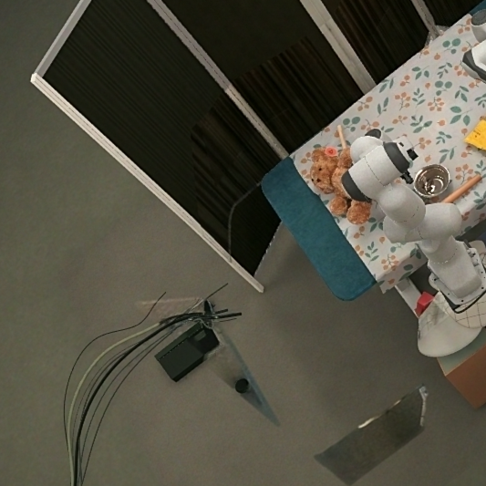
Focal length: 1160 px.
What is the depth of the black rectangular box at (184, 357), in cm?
529.2
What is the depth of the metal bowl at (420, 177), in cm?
423.2
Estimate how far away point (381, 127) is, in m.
4.387
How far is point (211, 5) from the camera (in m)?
4.276
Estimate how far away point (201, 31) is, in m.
4.366
